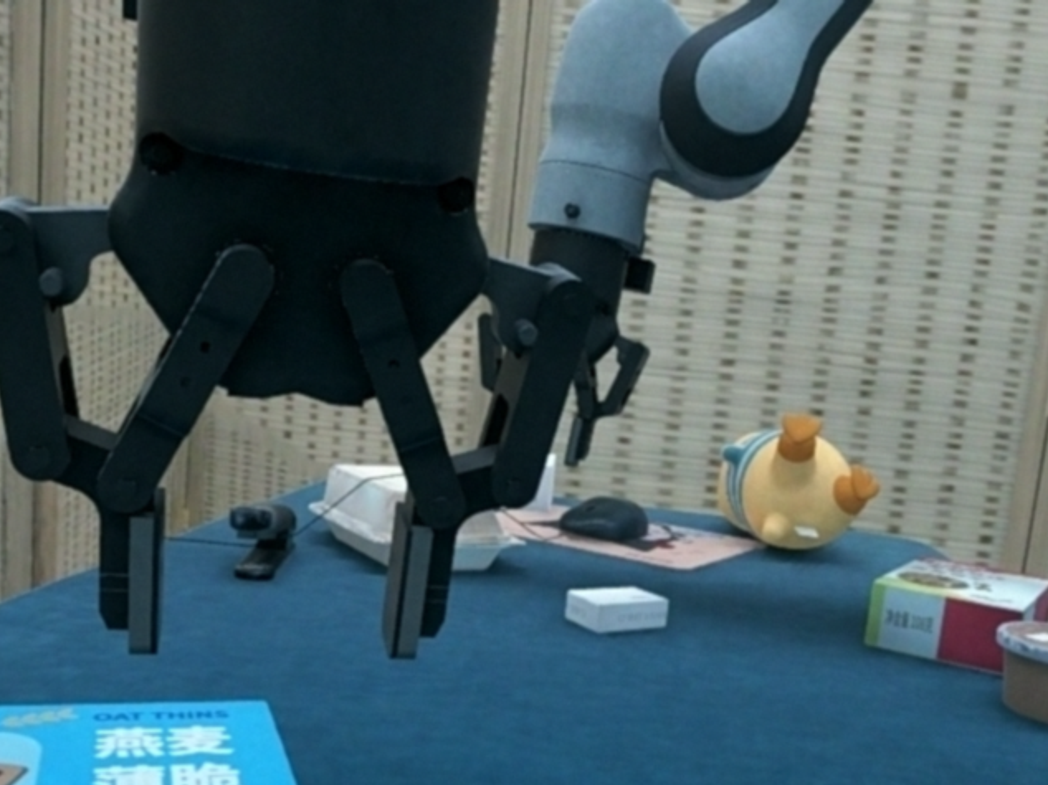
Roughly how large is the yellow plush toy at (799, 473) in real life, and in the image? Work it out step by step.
True size ≈ 12.3 cm
Edge pixels: (743, 528), (830, 444)
Size in pixels = sqrt((830 - 743)^2 + (528 - 444)^2) = 121 px
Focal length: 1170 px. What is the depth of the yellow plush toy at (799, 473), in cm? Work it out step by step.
Depth = focal length * true size / size in pixels = 1170 * 12.3 / 121 = 118.9 cm
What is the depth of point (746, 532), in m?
1.29
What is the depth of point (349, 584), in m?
0.86
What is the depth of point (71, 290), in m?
0.26
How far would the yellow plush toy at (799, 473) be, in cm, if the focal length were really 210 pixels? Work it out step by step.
Depth = focal length * true size / size in pixels = 210 * 12.3 / 121 = 21.3 cm
